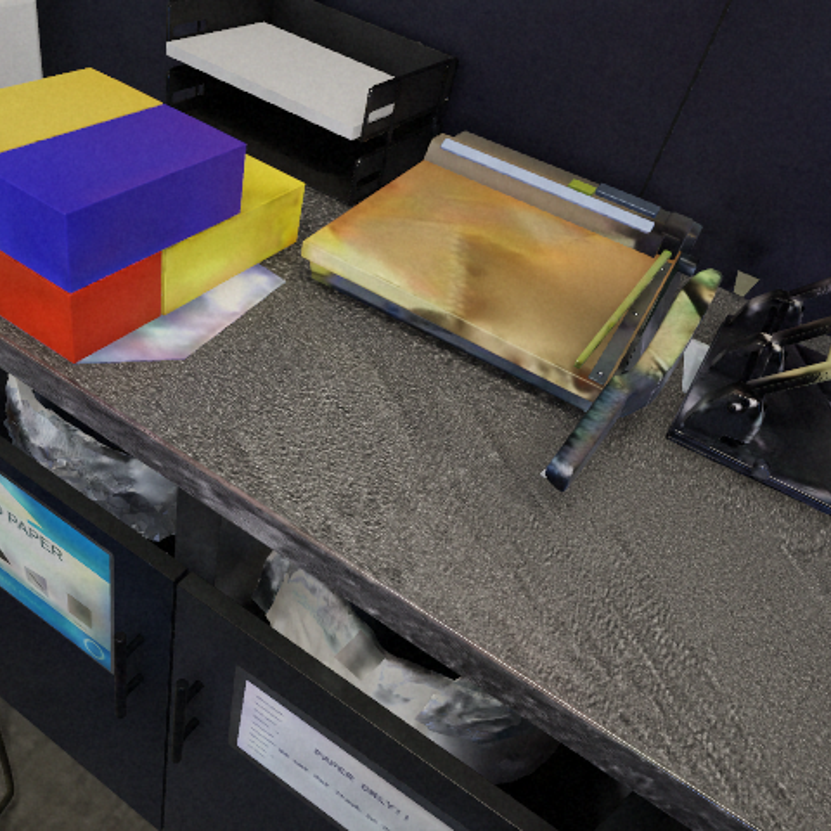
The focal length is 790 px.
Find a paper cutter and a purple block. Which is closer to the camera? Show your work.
Paper cutter: at (553, 244), depth: about 80.8 cm
Purple block: at (123, 208), depth: about 57.9 cm
Compare the depths: 57.9 < 80.8
Answer: purple block
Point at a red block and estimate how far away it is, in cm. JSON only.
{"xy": [134, 296], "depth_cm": 64.0}
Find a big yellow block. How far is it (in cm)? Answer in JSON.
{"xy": [63, 108], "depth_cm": 64.9}
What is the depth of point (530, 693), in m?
0.492
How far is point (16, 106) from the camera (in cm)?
63.6
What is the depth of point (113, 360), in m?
0.632
